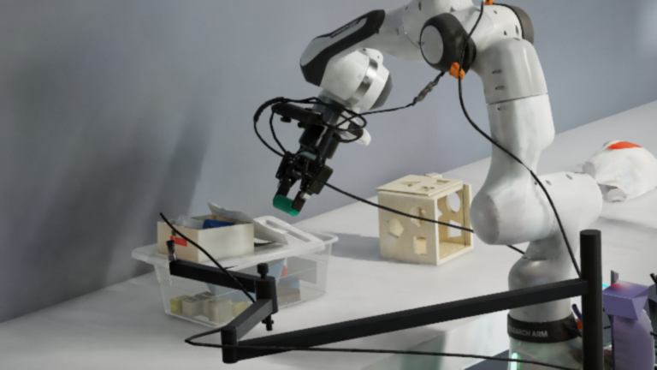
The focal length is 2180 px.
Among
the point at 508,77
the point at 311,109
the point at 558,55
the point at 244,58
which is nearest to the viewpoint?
the point at 508,77

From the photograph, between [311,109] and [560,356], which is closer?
[560,356]

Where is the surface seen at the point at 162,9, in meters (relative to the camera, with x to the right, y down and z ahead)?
(-0.339, -0.356, 4.439)

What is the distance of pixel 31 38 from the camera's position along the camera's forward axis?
418.6 cm

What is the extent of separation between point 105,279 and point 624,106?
1.86m

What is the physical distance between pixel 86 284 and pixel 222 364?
56.6 cm

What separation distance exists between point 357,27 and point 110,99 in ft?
1.89

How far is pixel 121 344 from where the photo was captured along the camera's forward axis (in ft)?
13.29

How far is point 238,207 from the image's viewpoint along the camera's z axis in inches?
184.37

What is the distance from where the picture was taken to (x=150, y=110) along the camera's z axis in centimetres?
444.9

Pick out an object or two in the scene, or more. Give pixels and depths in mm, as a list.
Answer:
- shape sorter sliding lid (423, 184): 4515 mm
- white bag (619, 170): 4874 mm
- green cylinder block (287, 204): 4277 mm

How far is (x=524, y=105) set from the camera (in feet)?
12.42

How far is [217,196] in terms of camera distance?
4631mm

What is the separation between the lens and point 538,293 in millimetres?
3405

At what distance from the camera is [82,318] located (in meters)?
4.22

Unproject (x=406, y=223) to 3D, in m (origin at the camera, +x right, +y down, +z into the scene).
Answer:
(0.160, 0.080, 4.464)

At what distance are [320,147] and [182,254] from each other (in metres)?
0.36

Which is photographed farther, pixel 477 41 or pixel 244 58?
pixel 244 58
